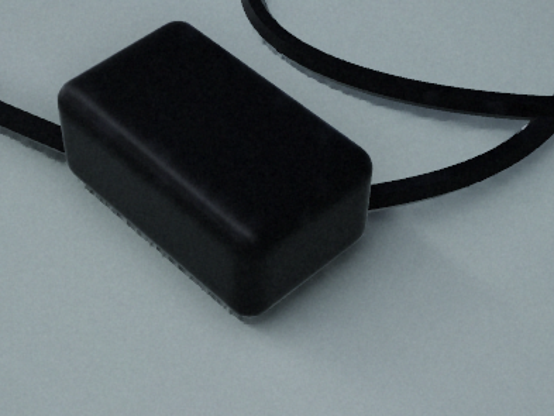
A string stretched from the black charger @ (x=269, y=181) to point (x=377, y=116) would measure 49 mm.
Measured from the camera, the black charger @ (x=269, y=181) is 190 mm away.
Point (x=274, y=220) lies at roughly 185 mm from the camera.
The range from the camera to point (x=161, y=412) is 187 mm.
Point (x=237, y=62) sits 208 mm from the camera.
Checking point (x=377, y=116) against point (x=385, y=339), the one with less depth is point (x=385, y=339).
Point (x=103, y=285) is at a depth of 203 mm.
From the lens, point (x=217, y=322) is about 199 mm away.
